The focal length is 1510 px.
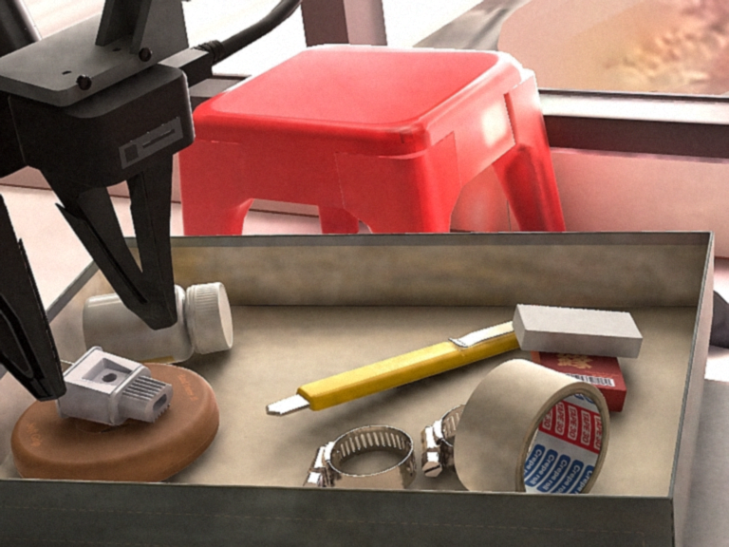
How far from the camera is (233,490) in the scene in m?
0.543

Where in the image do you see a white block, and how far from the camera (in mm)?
(564,333), 628 mm

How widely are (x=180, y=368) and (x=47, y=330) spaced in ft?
0.527

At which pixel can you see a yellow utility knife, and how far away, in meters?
(463, 350), 0.659 meters

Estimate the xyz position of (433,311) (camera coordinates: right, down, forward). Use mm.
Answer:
(33, 18, 724)

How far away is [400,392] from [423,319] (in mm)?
73

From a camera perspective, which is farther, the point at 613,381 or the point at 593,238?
the point at 593,238

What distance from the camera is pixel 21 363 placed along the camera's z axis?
52.0 cm

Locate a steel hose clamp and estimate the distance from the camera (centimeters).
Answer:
(330,477), 59.1 centimeters

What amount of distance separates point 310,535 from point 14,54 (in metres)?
0.200

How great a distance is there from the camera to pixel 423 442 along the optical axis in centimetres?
59.7

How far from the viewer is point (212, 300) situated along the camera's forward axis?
690 millimetres

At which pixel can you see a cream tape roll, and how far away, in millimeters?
(583, 417), 563 millimeters

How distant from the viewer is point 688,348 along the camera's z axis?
661 millimetres

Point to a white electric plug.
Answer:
[100, 378]

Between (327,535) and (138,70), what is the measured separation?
18.6 cm

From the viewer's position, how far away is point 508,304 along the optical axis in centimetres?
72.2

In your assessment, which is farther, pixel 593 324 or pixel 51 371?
pixel 593 324

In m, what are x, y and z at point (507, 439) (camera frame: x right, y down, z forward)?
(0.050, 0.058, 0.530)

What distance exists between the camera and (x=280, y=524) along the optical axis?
544mm

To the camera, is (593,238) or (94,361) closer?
(94,361)

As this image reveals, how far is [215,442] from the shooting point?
636 mm
